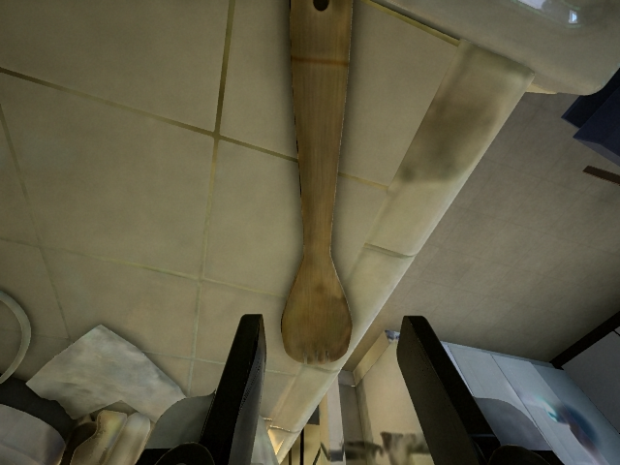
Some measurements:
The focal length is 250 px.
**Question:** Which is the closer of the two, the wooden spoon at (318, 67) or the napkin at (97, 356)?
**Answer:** the wooden spoon

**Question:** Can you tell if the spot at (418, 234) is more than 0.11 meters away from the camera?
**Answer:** yes

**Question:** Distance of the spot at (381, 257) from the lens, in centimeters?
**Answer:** about 18.8 centimeters

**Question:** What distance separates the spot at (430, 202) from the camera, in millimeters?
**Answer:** about 164 millimeters

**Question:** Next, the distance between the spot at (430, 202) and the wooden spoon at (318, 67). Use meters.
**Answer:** about 0.105 meters

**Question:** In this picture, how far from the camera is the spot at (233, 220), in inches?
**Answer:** about 6.8 inches

